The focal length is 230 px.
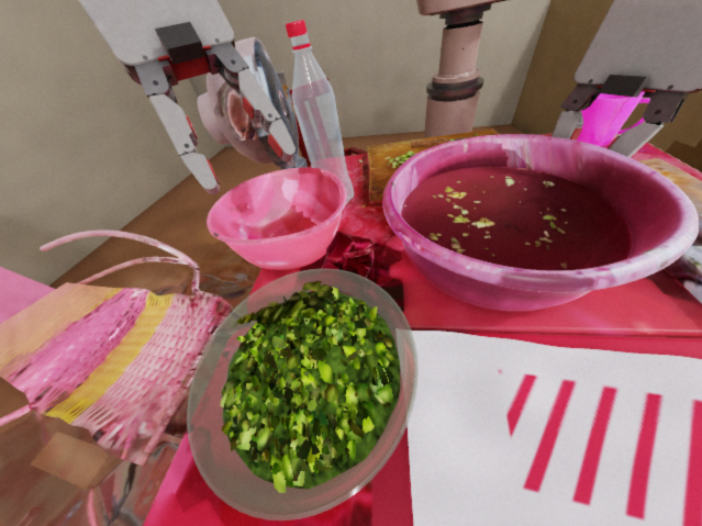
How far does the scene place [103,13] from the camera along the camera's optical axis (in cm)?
26.8

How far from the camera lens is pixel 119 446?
551 mm

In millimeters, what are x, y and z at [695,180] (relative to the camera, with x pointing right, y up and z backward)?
(578, 138, -384)

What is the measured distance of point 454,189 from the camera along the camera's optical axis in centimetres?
42.7

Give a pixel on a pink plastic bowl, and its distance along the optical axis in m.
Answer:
(268,205), 0.514 m

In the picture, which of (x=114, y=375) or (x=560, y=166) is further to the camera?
(x=114, y=375)

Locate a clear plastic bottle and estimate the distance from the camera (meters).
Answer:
[318,131], 0.427 meters

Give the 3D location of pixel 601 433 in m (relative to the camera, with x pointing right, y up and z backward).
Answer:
(0.243, -0.164, -0.223)

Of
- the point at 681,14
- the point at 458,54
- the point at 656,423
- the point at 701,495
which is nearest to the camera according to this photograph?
the point at 701,495

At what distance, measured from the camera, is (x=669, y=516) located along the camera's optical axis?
18.5 cm

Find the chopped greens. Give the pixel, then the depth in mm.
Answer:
[302, 381], 256 mm

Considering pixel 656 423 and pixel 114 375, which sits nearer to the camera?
pixel 656 423

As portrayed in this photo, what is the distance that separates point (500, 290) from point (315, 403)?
0.791 feet

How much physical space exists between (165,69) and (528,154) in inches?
22.68

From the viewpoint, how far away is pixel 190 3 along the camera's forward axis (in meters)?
0.298

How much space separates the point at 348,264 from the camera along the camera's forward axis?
1.232 feet

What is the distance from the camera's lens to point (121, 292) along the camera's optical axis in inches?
37.98

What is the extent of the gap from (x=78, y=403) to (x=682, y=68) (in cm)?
140.4

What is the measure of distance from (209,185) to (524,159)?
0.533 meters

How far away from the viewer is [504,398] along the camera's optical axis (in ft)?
0.831
